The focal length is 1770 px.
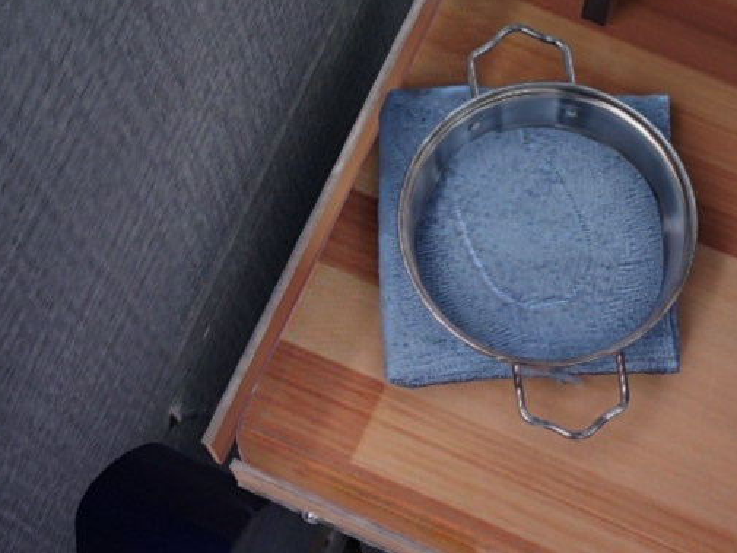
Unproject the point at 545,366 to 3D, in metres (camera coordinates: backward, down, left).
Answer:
(-0.586, 0.030, -0.059)

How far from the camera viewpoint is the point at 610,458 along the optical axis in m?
0.60

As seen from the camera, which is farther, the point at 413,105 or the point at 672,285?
the point at 413,105

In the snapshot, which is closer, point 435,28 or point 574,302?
point 574,302

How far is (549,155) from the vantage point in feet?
2.02

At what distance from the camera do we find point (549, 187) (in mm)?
612

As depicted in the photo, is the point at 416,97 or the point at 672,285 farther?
the point at 416,97

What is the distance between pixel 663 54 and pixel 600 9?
2.9 cm

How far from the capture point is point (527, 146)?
615 mm

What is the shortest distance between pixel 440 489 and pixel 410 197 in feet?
0.32

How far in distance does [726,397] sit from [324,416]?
5.39 inches

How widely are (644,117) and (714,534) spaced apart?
0.14 meters

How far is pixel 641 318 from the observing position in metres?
0.60

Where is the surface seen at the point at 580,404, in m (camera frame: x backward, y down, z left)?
(-0.602, 0.044, -0.072)

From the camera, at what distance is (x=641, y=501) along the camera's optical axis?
593 mm

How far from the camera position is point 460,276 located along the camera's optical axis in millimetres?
604

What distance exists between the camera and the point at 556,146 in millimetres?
615
